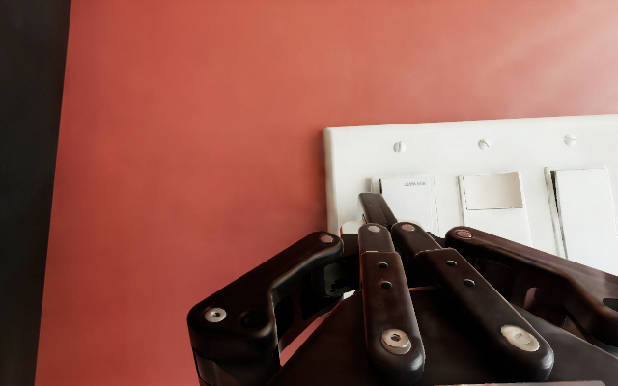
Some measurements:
**How much distance separates the camera from the surface at [220, 347] in mm? Answer in a sentence.**
The camera is 81 mm from the surface at [220, 347].

**What's the range from the camera to the surface at [137, 44] in mm? Tell me briefly.**
Estimated at 206 mm.

**Checking: how far is the rocker switch located at [476, 198] from my camera right now in mm? Tell me briefly.**
Maybe 175 mm.

